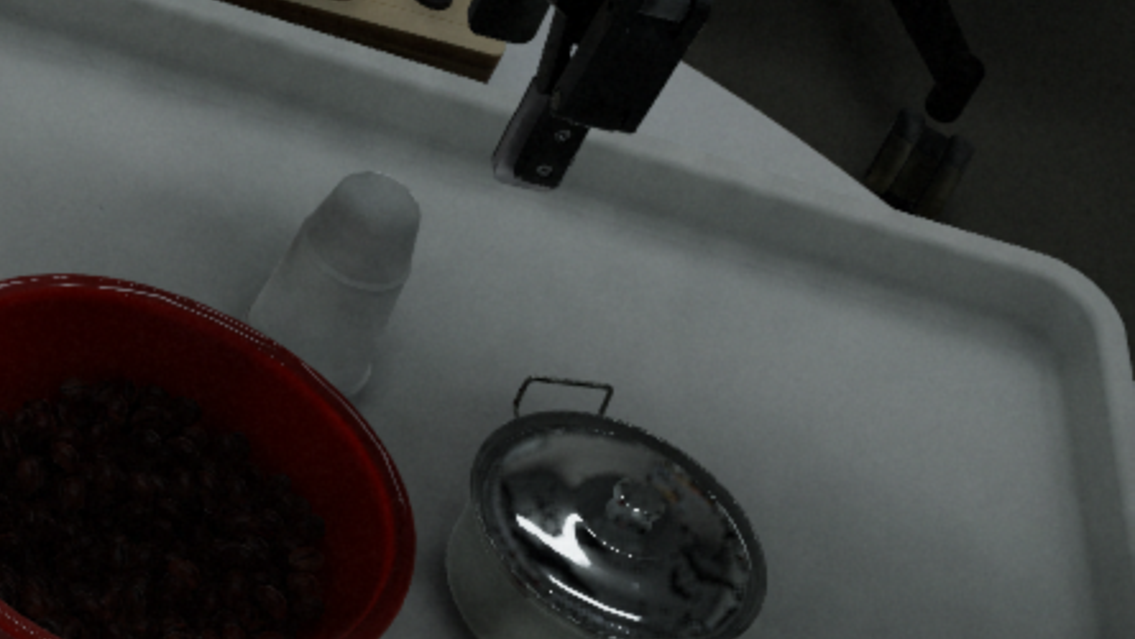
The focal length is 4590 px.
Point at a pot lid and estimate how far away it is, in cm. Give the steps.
Position in the image: (581, 543)
Opposite edges: (480, 467), (753, 603)
Apparent span = sqrt((753 - 480)**2 + (603 - 467)**2) = 305 px
Real span ~ 9.4 cm
Depth = focal length * real span / apparent span = 4590 * 9.4 / 305 = 141.5 cm
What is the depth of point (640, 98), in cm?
131.2
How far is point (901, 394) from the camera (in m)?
1.573
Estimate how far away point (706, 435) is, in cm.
152.0
